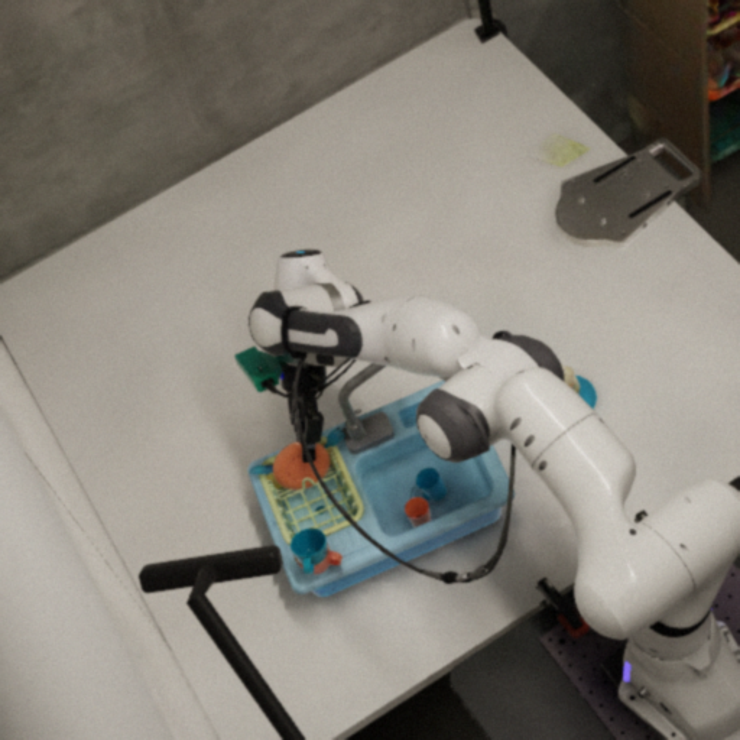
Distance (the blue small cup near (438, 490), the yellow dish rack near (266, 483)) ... 0.3 m
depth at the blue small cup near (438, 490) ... 2.5 m
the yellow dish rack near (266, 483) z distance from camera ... 2.6 m
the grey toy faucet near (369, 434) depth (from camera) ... 2.6 m
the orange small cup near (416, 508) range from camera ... 2.5 m
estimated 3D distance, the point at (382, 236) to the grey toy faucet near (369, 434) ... 0.5 m
